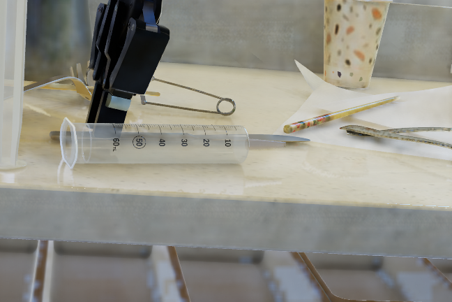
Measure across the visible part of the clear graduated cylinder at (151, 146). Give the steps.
Real span ~ 14.3 cm
Opposite edges: (60, 142), (248, 151)
Span in pixels = sqrt((248 - 60)**2 + (151 - 142)**2) = 188 px
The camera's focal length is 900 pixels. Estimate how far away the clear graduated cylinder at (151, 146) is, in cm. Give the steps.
Depth = focal length * real span / span in pixels = 900 * 14.3 / 188 = 68.5 cm
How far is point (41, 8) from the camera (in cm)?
92.1
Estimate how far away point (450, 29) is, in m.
1.252
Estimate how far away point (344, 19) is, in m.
1.110
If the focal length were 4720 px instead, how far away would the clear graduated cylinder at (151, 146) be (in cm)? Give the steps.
Depth = focal length * real span / span in pixels = 4720 * 14.3 / 188 = 359.0 cm
